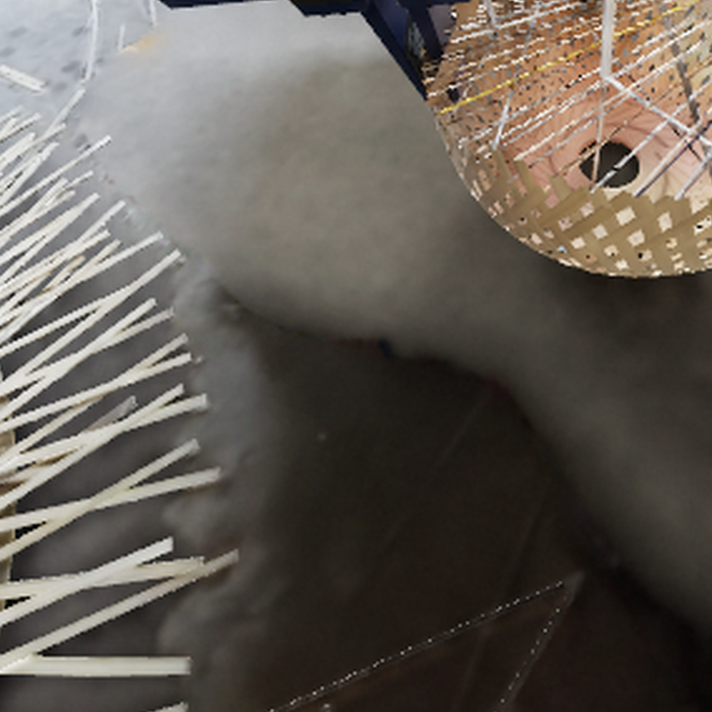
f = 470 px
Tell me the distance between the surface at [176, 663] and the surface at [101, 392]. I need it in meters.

Approximately 0.123 m

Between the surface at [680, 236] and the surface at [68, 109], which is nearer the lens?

The surface at [680, 236]

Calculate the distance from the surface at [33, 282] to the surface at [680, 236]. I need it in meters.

Approximately 0.345 m

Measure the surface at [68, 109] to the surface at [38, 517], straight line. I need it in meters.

Approximately 0.277 m

